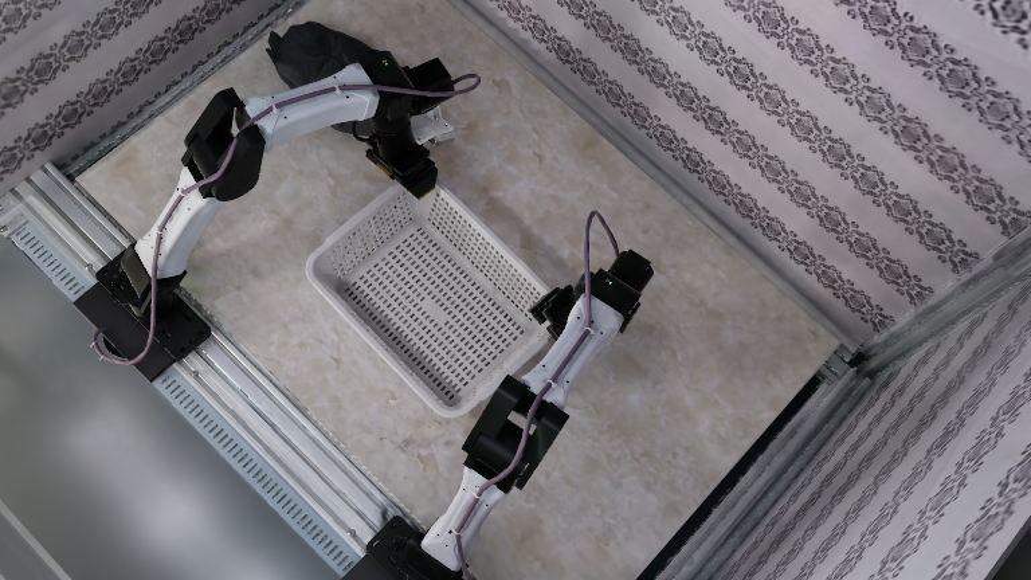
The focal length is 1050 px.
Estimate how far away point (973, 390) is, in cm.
113.5
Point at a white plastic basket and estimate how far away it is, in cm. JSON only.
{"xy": [338, 301], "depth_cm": 159.0}
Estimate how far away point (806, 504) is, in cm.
146.6
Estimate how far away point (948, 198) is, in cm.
139.2
